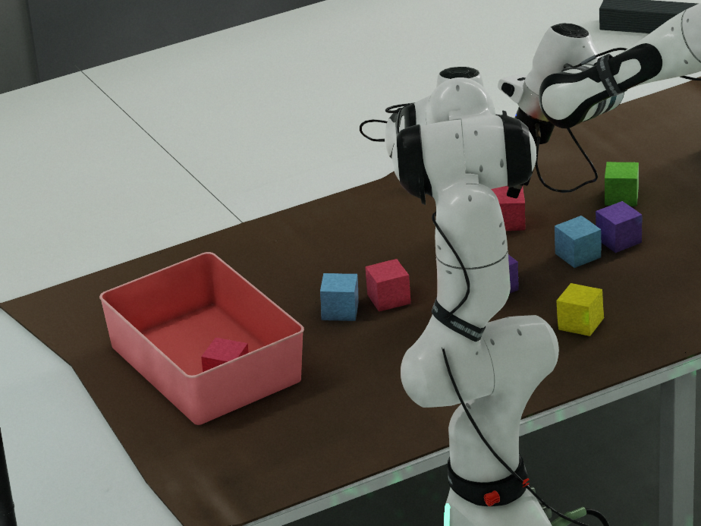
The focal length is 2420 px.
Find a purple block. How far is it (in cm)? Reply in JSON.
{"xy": [612, 219], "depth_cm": 446.5}
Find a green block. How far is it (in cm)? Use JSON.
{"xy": [617, 189], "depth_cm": 460.5}
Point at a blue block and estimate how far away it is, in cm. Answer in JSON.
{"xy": [342, 297], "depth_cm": 430.3}
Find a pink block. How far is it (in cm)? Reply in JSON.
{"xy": [385, 285], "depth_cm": 432.7}
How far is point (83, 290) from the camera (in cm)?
445.5
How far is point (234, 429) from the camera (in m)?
4.06
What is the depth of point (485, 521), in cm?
381.6
